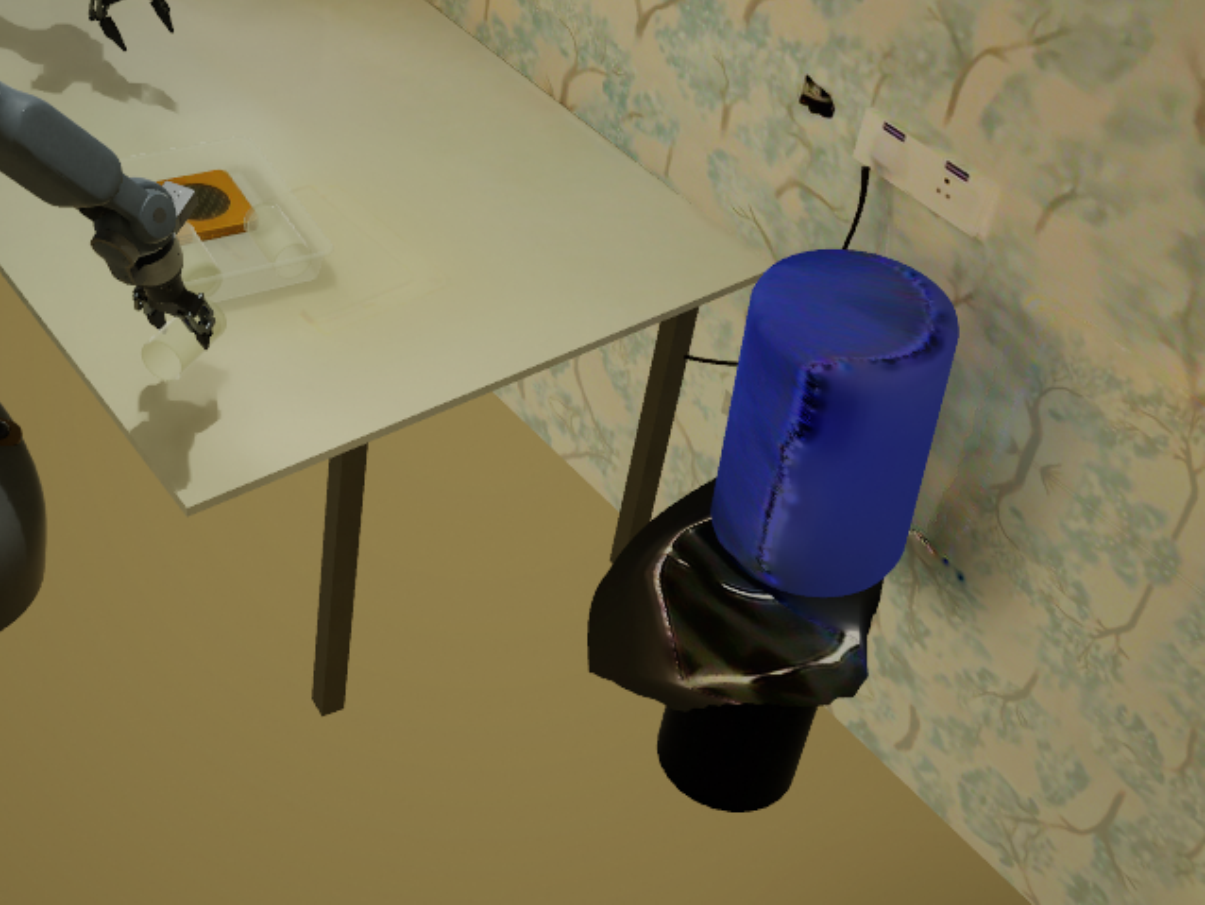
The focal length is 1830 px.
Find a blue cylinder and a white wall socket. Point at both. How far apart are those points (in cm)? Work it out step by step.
Blue cylinder: pixel (796, 478), depth ≈ 238.0 cm
White wall socket: pixel (888, 161), depth ≈ 259.1 cm
Offset in the image plane ≈ 46.7 cm
Depth offset = 259.1 - 238.0 = 21.1 cm
Straight-line distance = sqrt(offset in the image plane^2 + depth offset^2) = sqrt(46.7^2 + 21.1^2) = 51.2 cm
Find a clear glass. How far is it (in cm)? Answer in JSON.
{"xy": [174, 348], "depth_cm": 238.1}
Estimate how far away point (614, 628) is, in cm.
264.9
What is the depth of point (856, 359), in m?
2.260
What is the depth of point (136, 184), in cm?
213.2
